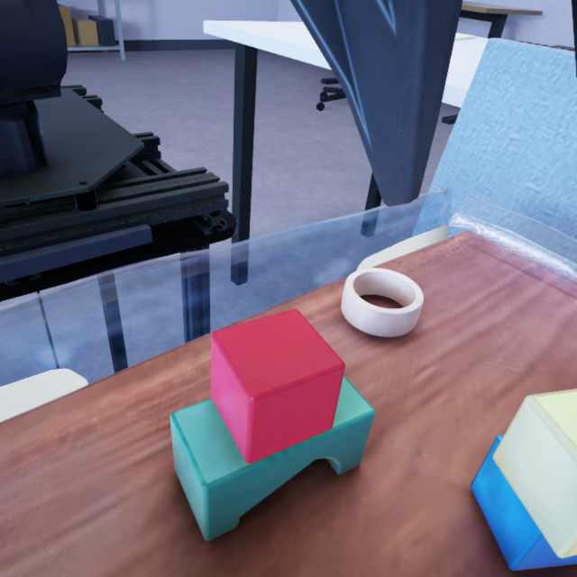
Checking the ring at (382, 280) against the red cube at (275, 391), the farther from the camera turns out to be the ring.
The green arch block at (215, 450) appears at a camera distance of five inches.
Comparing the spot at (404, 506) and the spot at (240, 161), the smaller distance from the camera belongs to the spot at (404, 506).
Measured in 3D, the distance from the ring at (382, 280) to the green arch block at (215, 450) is six inches.
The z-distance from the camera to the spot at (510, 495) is six inches.
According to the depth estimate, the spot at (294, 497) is six inches from the camera.
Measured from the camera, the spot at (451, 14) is three inches away.
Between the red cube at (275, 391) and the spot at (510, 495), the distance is three inches.
